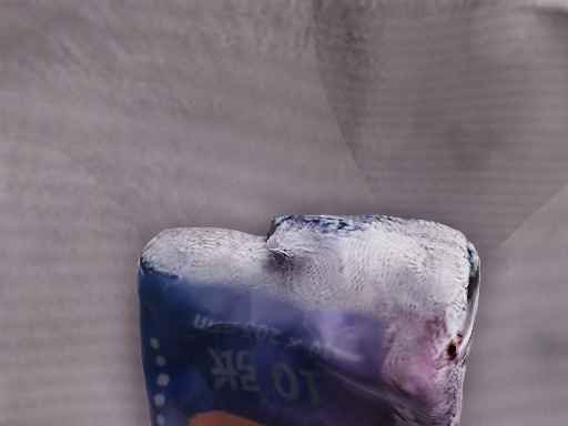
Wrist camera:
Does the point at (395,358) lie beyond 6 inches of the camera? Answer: No
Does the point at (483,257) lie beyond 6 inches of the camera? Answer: No
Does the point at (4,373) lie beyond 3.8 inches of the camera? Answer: Yes
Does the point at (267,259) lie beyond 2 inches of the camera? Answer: Yes
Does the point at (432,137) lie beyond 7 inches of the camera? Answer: No
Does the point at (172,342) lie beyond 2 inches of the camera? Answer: Yes
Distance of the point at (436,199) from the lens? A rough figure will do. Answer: From where the picture was taken, the point at (436,199) is about 4 inches away.
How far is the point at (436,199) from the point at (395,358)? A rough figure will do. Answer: A straight line from the point at (436,199) to the point at (395,358) would be 1 inch long.
